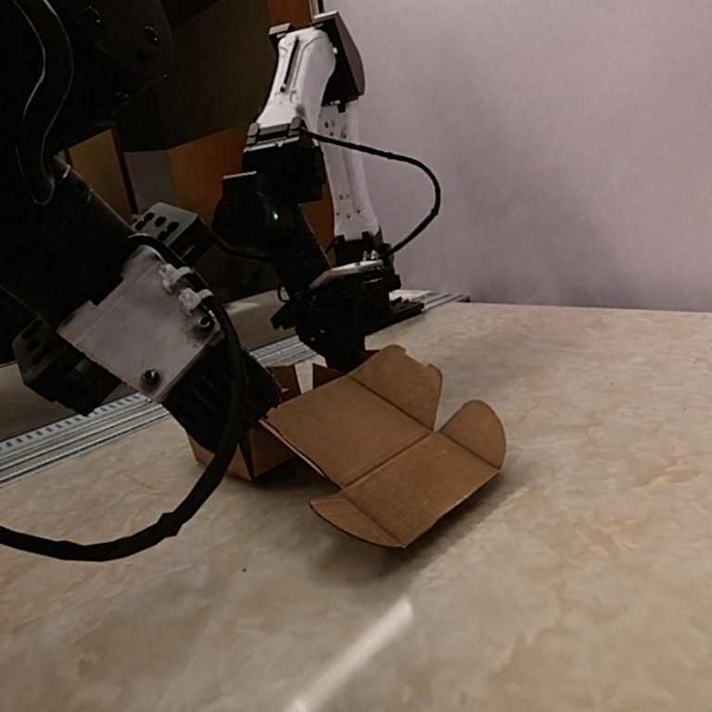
Operator: Find the distance between the brown cardboard box at <373, 405> and the camera. Round it. Reply in plain English.
Robot: Seen from the camera, the brown cardboard box at <373, 405> lies at a depth of 45 centimetres.
Operator: Please tell me the depth of the point at <491, 273> as seen from the camera. Round it. Reply in plain English.
Robot: The point at <491, 273> lies at roughly 102 centimetres from the camera.
Operator: Distance between the brown cardboard box at <373, 405> and the point at <336, 76> please
Round it. Reply in plain English.
Robot: The distance of the brown cardboard box at <373, 405> from the point at <336, 76> is about 51 centimetres.
